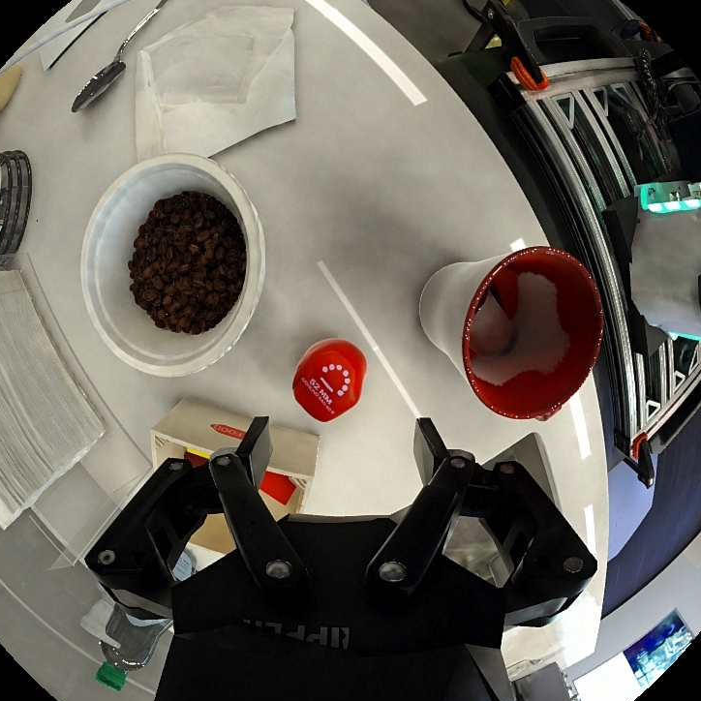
Depth of the clear holder located at (x=96, y=489) from the viewer? Answer in cm. Format: JSON
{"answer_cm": 19.4}
Depth of the white bowl located at (x=116, y=229) from the viewer? Answer in cm. Format: JSON
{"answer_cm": 18.0}
Depth of the point at (x=232, y=67) from the viewer? Answer in cm. Format: JSON
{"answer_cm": 17.3}
